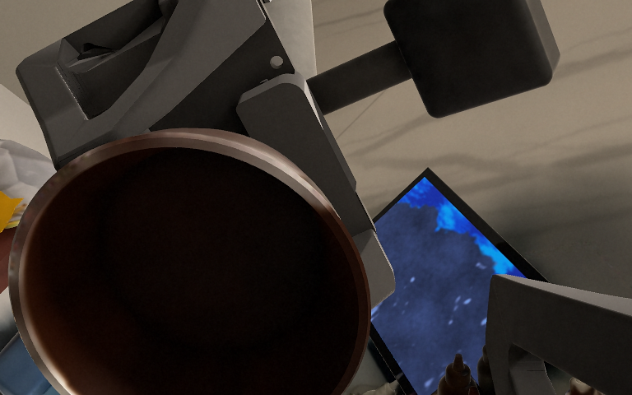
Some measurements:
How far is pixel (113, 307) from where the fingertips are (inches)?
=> 1.7 inches
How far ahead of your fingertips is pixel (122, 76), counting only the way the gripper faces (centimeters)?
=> 7.3 centimeters
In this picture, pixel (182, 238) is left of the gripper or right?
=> left
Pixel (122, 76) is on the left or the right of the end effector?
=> left
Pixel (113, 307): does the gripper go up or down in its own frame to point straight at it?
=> down
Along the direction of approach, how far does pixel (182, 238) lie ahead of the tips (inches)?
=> 1.1 inches
